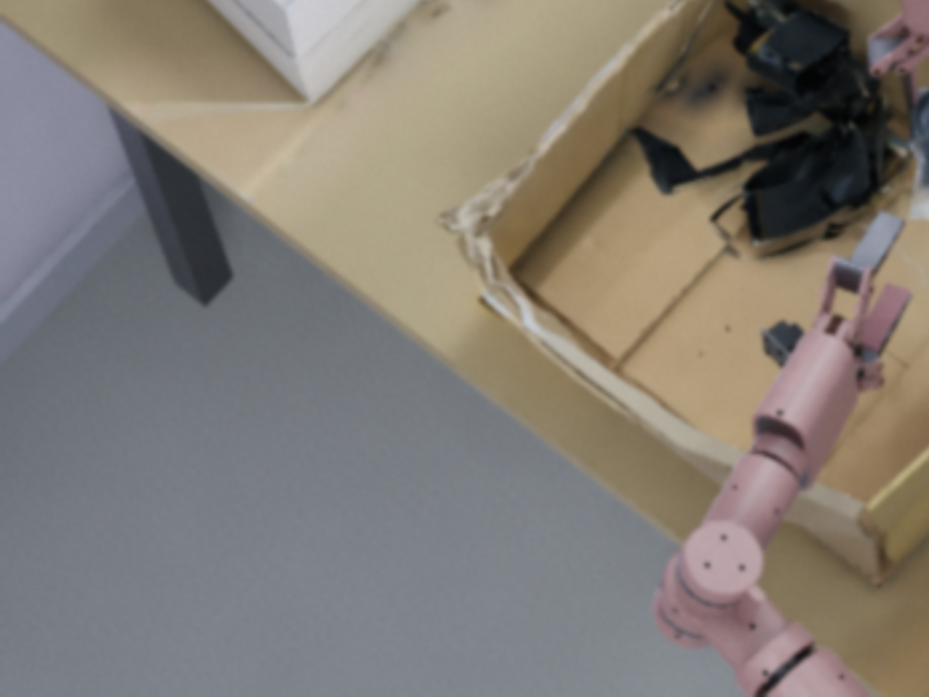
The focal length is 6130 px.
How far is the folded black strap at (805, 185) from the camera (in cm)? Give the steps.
Actual size ≈ 13.7 cm
Endpoints: (747, 217), (900, 136)
Size in pixels = √((900 - 747)² + (217 - 136)²) = 173 px
Depth = focal length × actual size / size in pixels = 6130 × 13.7 / 173 = 485.4 cm
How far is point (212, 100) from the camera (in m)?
4.83
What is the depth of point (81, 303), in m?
5.57
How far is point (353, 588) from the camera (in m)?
5.45
